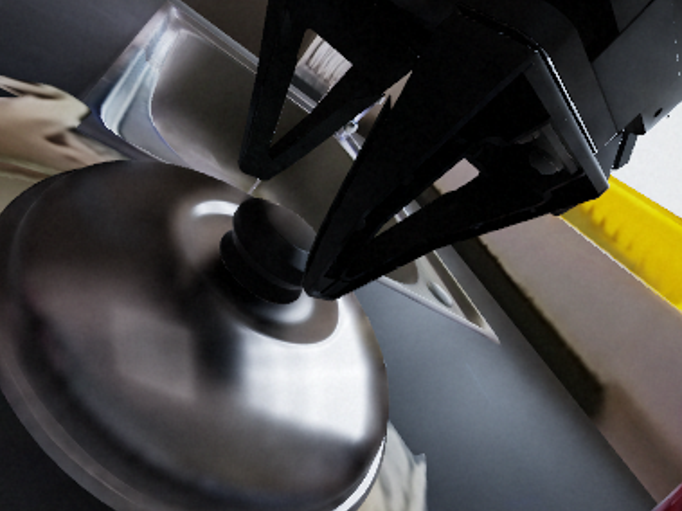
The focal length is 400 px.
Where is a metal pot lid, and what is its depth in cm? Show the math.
Location: (260, 432)
Endpoints: (117, 510), (249, 194)
Span in the image = √((249 − 117)² + (510 − 194)²) = 342 px
Physical span ≈ 9.4 cm
Depth = focal length × physical span / span in the image = 400 × 9.4 / 342 = 11.0 cm
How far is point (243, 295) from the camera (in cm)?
13.6
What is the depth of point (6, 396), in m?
0.088
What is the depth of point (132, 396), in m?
0.091
